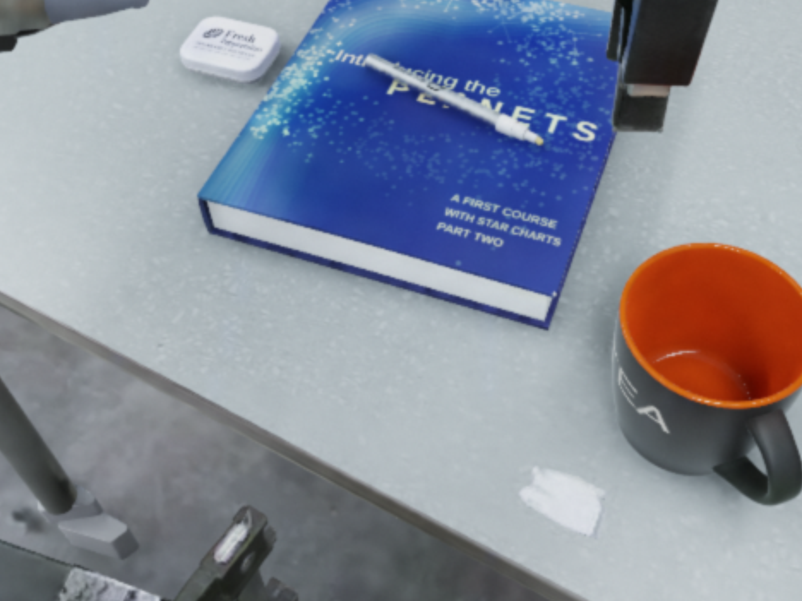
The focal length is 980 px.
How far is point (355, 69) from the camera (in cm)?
61.9
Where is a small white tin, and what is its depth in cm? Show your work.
Pixel: (215, 47)
Edge pixels: (187, 39), (274, 60)
Apparent span = sqrt((274 - 187)^2 + (60 - 39)^2) = 89 px
Real span ≈ 6.2 cm
Distance from the camera = focal length * real span / apparent span = 980 * 6.2 / 89 = 68.3 cm
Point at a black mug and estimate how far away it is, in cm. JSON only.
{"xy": [681, 413], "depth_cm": 42.4}
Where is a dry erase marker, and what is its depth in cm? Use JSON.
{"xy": [405, 76], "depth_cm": 60.2}
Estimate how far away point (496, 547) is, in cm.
46.0
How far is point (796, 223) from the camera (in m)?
0.58
